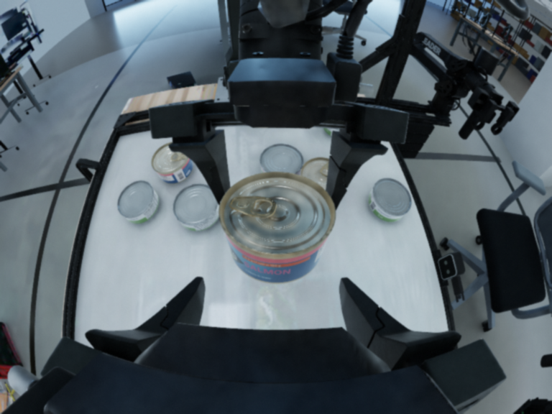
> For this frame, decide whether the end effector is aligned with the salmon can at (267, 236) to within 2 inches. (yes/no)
Yes.
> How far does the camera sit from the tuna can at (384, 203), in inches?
16.5
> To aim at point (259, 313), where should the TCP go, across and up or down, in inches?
left by 1.0, then down by 7.8
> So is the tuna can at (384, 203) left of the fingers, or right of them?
right
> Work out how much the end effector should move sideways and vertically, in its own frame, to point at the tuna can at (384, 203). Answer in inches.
right by 8.2, then down by 2.5
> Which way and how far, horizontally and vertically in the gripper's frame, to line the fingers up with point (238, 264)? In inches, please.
left by 1.1, then down by 0.4
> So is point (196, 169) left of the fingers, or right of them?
left
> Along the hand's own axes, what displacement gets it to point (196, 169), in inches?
left by 6.6, then down by 1.0, then forward by 14.7
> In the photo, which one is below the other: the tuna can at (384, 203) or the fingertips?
The fingertips.
